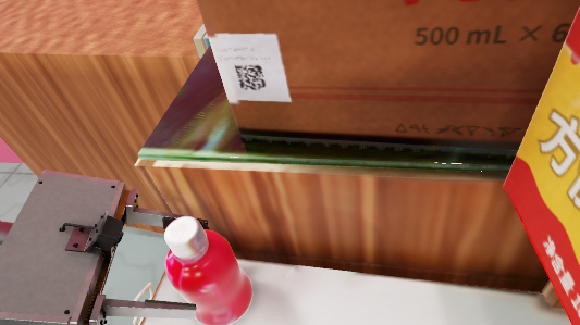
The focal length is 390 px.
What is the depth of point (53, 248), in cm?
35.7
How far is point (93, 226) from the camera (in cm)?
37.3
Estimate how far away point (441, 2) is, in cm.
26.9
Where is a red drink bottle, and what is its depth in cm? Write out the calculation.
Location: (222, 286)
Edges: (183, 297), (238, 264)
Apparent span = sqrt((238 - 183)**2 + (297 - 264)**2) = 64 px
Physical span ~ 6.4 cm
Depth = focal length * physical span / apparent span = 390 * 6.4 / 64 = 39.0 cm
